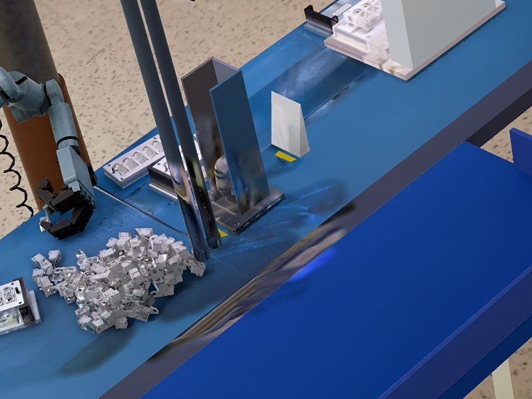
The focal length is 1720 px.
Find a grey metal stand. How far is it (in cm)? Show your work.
Position in the image: (228, 126)
Edge pixels: (200, 64), (254, 218)
Size in the image = √((254 - 200)² + (218 - 64)²) = 163 px
Physical size ≈ 34.5 cm
Distance from the camera = focal length · physical size / size in the image = 1720 · 34.5 / 163 = 364.0 cm
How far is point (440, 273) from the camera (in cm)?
326.1
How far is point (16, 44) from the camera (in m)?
3.825
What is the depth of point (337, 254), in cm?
336.2
